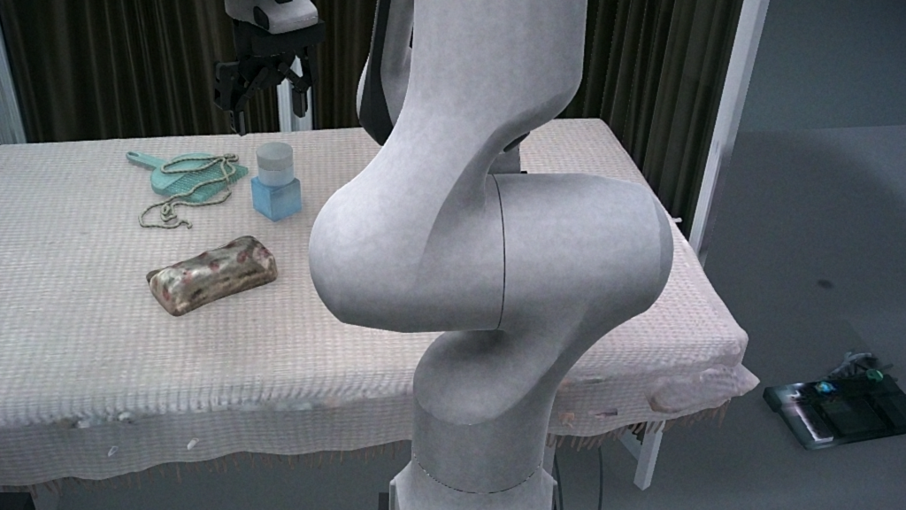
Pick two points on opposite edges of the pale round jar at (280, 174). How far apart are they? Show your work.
Physical span ≈ 5.0 cm
Edges: (258, 176), (294, 173)
Span in pixels = sqrt((294 - 258)^2 + (176 - 173)^2) = 36 px
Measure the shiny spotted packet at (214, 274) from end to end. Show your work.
Physical span ≈ 15.3 cm
Edges: (154, 297), (271, 253)
Span in pixels = sqrt((271 - 154)^2 + (297 - 253)^2) = 125 px
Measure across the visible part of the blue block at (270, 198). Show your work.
Physical span ≈ 7.0 cm
Edges: (252, 199), (300, 197)
Span in pixels = sqrt((300 - 252)^2 + (199 - 197)^2) = 48 px
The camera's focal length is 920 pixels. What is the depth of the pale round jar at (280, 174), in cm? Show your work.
Depth = focal length * physical span / span in pixels = 920 * 5.0 / 36 = 127.8 cm
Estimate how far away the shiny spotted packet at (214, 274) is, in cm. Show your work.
Depth = focal length * physical span / span in pixels = 920 * 15.3 / 125 = 112.6 cm
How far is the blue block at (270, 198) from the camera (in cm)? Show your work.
Depth = focal length * physical span / span in pixels = 920 * 7.0 / 48 = 134.2 cm
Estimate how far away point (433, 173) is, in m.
0.578
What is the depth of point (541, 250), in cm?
60.4
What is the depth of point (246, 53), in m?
1.164
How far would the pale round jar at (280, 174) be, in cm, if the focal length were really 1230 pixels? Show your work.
Depth = focal length * physical span / span in pixels = 1230 * 5.0 / 36 = 170.8 cm
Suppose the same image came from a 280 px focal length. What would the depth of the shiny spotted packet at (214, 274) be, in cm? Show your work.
Depth = focal length * physical span / span in pixels = 280 * 15.3 / 125 = 34.3 cm
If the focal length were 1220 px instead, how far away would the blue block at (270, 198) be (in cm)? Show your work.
Depth = focal length * physical span / span in pixels = 1220 * 7.0 / 48 = 177.9 cm
